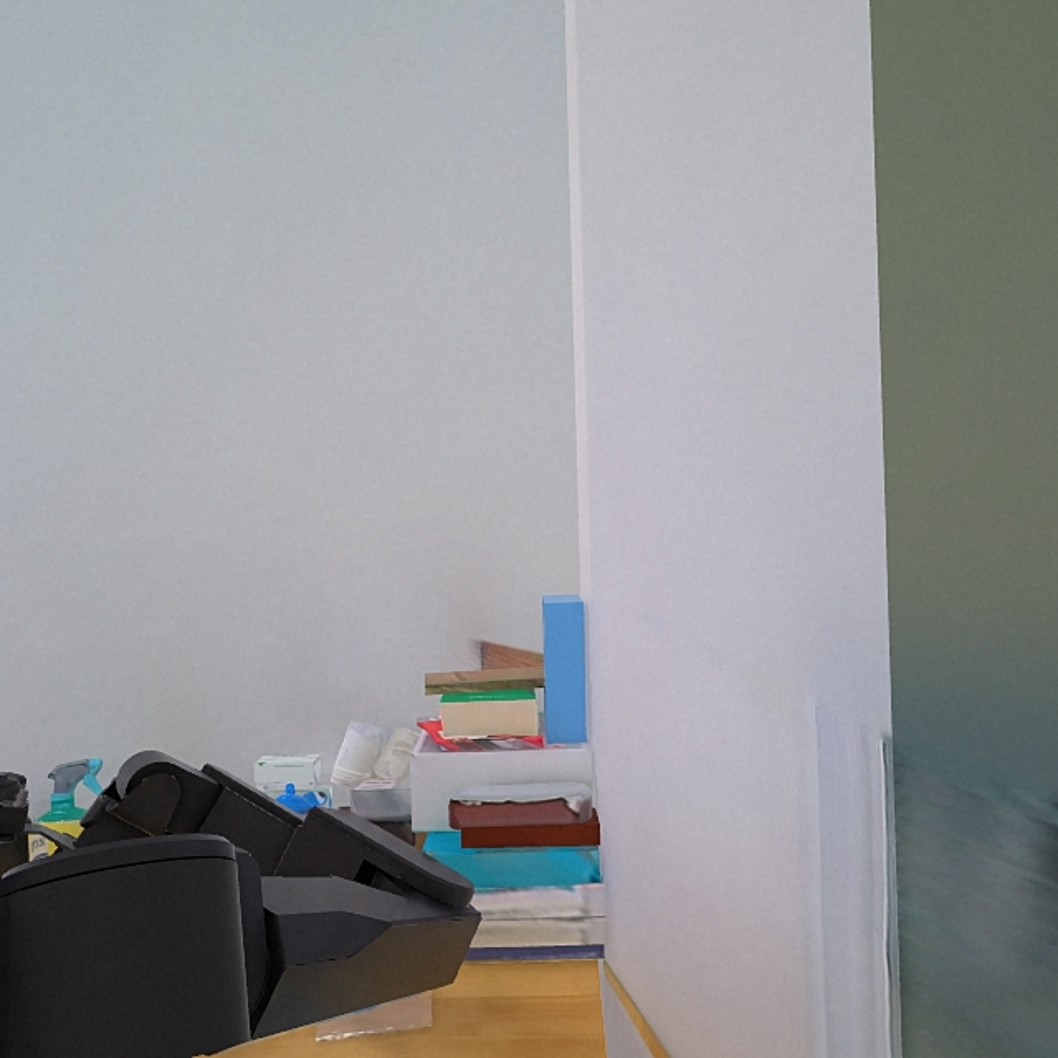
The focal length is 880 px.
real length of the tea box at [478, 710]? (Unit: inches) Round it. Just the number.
5
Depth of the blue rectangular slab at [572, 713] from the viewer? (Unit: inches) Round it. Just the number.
46
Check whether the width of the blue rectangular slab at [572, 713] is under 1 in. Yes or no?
no
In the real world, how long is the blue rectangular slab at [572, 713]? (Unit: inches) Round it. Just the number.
8
